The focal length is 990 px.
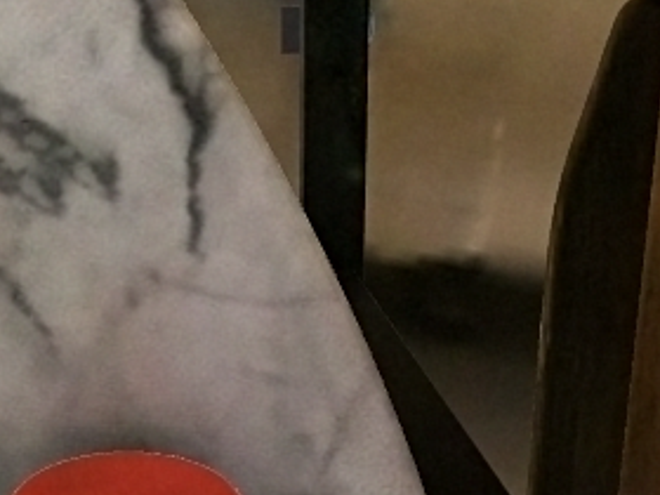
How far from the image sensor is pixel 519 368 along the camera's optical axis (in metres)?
1.048

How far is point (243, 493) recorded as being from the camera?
21.1 cm

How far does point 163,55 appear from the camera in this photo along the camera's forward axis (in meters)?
0.186

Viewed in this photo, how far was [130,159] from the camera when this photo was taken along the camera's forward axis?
19.0cm

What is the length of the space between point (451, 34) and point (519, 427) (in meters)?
0.407

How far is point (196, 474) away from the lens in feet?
0.614

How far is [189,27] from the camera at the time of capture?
0.609 ft

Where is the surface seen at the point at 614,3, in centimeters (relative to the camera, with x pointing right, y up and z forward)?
(25.5, 22.3, 96.8)

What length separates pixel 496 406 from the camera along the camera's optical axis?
41.50 inches

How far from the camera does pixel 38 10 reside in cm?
18.0

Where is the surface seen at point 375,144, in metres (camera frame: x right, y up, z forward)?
(0.041, 0.097, 0.964)

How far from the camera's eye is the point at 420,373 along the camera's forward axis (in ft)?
2.098

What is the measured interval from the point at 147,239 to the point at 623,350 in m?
0.099

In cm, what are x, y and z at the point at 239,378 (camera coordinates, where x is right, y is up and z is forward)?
(-1.9, -2.7, 20.5)
